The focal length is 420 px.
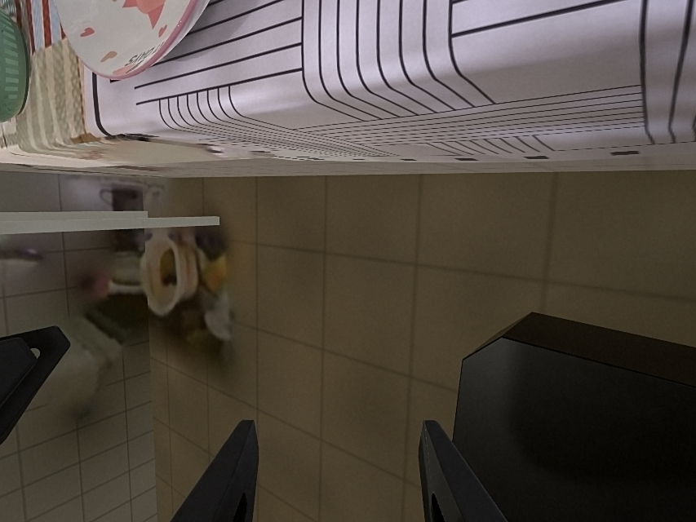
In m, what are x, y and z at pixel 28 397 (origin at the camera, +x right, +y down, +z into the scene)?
(-0.183, 0.078, 0.235)

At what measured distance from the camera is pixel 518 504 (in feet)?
2.382

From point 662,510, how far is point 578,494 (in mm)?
106

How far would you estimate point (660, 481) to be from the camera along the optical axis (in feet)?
1.974

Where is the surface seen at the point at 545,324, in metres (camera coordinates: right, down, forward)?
(0.373, 0.120, 0.800)

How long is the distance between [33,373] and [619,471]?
0.747 m

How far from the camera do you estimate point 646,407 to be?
602mm

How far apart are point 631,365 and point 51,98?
790mm

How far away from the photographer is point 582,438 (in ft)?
2.150

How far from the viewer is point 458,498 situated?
0.245 feet

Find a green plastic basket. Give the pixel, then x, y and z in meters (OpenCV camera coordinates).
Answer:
[11,47], at (-0.306, -0.194, 0.373)

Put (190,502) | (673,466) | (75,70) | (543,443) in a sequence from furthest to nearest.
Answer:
1. (543,443)
2. (673,466)
3. (75,70)
4. (190,502)

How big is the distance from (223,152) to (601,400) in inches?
25.03

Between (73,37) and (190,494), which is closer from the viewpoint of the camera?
(190,494)

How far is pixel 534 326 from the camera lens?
78.0 centimetres

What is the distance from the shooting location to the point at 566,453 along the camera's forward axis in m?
0.672

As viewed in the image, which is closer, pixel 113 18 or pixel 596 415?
pixel 113 18

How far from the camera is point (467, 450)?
2.535 ft
